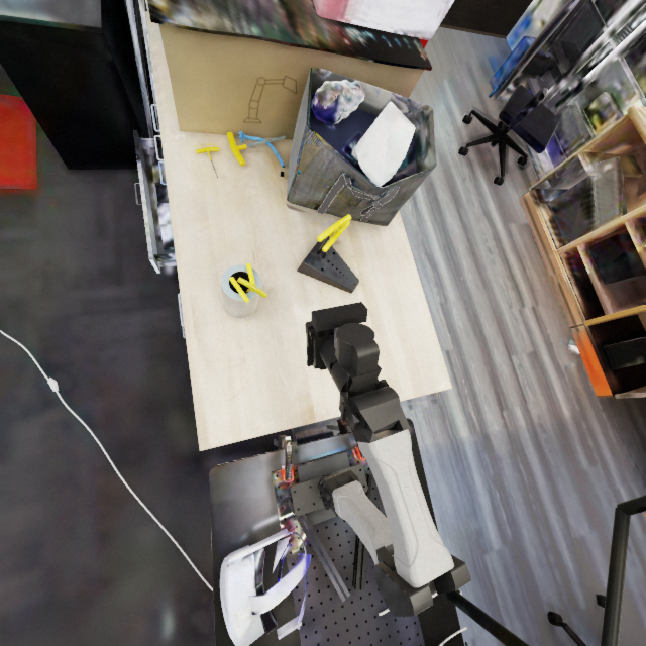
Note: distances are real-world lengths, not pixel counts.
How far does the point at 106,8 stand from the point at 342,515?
2053 millimetres

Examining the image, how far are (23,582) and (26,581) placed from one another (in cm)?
1.0

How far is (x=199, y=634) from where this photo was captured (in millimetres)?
1414

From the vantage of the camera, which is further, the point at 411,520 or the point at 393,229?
the point at 393,229

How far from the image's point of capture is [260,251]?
3.407ft

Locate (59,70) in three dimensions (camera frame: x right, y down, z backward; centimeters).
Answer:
(-110.0, -105.4, -134.2)

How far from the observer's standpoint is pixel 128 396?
5.218 feet

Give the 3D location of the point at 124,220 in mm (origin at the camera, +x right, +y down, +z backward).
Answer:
(-1122, -580, -1821)

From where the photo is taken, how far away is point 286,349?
3.192 feet

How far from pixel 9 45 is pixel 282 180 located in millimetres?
1194

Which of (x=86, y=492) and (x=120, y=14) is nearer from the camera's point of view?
(x=86, y=492)

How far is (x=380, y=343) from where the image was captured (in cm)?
106.4

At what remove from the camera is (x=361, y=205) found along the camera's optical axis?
100.8cm

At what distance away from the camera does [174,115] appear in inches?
42.89

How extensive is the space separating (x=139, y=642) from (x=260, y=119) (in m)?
2.127

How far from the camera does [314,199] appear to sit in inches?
42.23

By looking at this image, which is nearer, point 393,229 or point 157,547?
point 393,229
